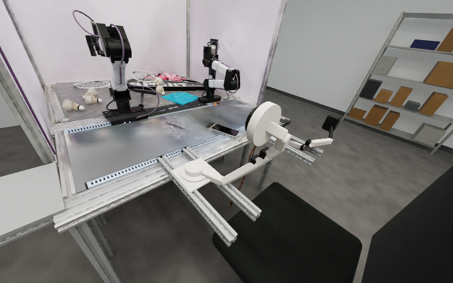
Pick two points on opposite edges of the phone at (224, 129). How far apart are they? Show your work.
Actual size ≈ 15.8 cm
Opposite edges: (212, 126), (238, 134)
Apparent size = √((238 - 212)² + (134 - 126)²) = 27 px
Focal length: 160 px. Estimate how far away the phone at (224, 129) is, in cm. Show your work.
Distance from the camera = focal length × actual size / apparent size = 160 × 15.8 / 27 = 93.6 cm
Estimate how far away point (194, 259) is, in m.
1.050
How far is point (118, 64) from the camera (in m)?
0.702
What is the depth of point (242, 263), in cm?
60.1
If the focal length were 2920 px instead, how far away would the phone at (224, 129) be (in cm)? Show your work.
Distance from the camera = focal length × actual size / apparent size = 2920 × 15.8 / 27 = 1708.7 cm
